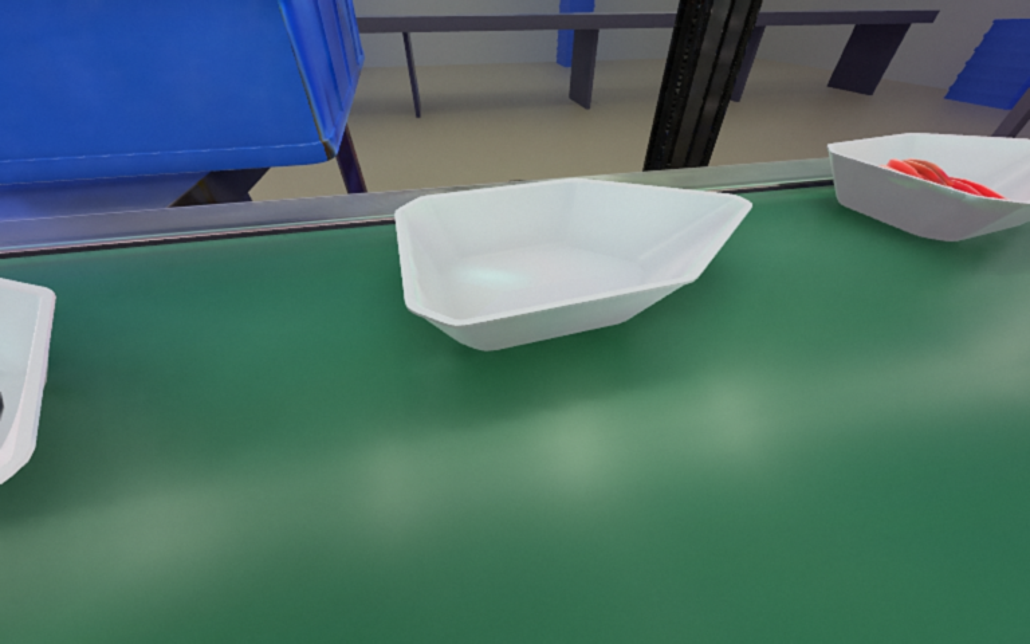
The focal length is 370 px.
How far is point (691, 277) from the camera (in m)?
0.104
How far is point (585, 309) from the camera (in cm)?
10.2
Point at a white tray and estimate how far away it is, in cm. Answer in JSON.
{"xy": [507, 273], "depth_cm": 14.9}
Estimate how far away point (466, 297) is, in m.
0.137
